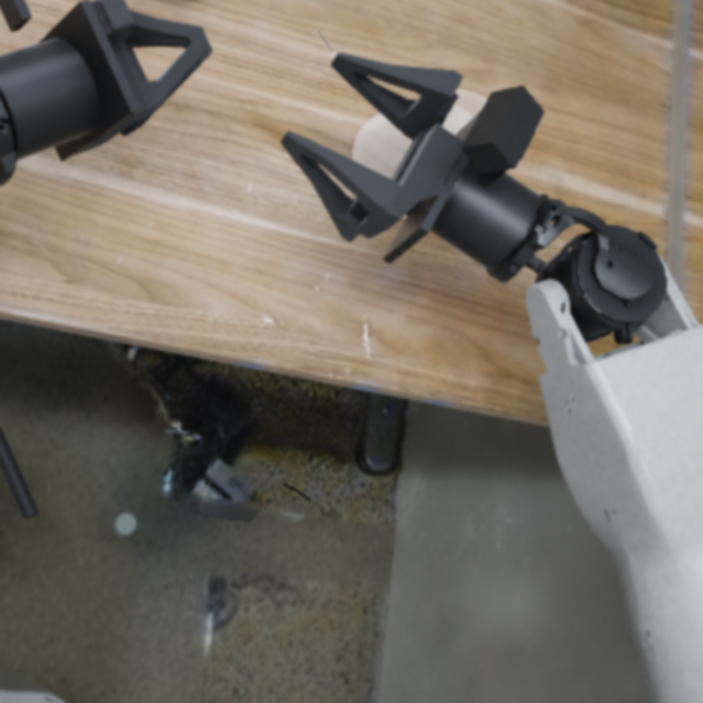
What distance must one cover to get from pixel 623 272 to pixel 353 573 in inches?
48.62

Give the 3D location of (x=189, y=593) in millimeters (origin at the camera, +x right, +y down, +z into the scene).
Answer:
(-244, 365, 1726)

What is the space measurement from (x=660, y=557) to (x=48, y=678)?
115.7 cm

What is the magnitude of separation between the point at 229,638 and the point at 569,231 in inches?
38.48

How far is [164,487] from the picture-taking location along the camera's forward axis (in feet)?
5.66

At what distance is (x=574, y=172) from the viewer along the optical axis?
3.419 ft

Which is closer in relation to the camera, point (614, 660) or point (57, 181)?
point (57, 181)

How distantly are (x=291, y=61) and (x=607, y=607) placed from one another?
2.708 ft

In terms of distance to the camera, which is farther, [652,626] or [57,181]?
[57,181]

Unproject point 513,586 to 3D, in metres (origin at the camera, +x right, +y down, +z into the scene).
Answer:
(0.221, 0.323, 1.594)

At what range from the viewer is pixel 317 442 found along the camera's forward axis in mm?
1854

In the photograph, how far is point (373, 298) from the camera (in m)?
0.93

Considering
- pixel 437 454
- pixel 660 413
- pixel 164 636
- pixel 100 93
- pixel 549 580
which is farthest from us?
pixel 437 454

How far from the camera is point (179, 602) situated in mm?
1717

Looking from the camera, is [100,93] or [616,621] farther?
[616,621]

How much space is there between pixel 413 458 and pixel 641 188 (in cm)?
89.8

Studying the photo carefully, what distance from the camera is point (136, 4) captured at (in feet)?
2.83

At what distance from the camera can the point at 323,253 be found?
0.91 m

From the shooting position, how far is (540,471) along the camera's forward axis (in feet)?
5.20

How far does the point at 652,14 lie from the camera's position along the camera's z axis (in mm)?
1112

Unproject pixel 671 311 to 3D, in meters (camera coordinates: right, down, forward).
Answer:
(0.204, -0.026, 0.736)

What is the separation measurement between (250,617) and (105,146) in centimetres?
108.6

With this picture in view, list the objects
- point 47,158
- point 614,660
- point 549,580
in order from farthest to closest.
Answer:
point 549,580, point 614,660, point 47,158
